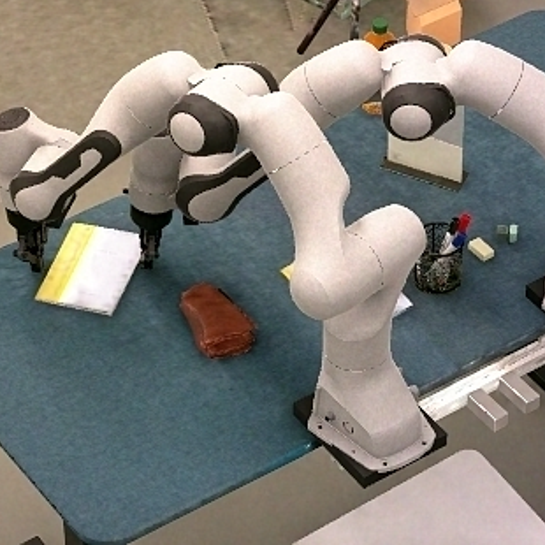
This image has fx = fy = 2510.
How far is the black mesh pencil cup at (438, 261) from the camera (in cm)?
440.9
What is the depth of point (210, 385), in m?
4.285
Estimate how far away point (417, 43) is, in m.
4.180
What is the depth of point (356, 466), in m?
4.102
